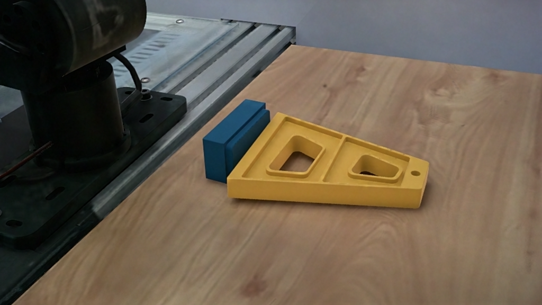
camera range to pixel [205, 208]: 15.9 in
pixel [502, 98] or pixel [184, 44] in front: Pixel [502, 98]
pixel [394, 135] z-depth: 18.7 in
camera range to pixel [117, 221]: 15.6 in
